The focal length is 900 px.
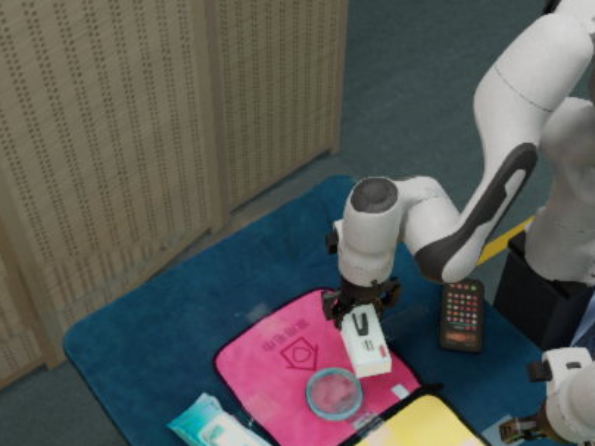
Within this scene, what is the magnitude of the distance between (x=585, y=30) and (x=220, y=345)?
86.3cm

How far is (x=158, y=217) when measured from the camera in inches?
99.17

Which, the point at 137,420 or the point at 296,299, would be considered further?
the point at 296,299

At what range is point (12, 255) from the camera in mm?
2110

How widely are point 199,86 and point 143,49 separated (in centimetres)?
27.2

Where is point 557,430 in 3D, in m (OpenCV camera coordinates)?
(0.356, 0.285, 1.231)

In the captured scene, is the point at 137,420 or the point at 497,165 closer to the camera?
the point at 497,165

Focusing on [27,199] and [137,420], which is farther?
[27,199]

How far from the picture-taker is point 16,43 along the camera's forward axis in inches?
70.30

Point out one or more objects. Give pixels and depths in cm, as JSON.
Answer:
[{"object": "black rectangular slab", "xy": [464, 292], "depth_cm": 175.7}, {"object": "white box", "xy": [354, 326], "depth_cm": 155.3}]

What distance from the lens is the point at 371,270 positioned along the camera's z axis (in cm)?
140.3

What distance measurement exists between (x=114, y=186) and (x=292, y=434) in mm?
965

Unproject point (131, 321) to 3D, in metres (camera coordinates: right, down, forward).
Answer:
(-0.313, 0.186, 1.717)

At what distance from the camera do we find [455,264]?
1.321m

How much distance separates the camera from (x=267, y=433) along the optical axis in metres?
1.567

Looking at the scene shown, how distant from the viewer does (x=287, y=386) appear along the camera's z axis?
162.8 centimetres

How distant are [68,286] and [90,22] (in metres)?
0.748

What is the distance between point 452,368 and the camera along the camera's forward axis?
1.657 meters
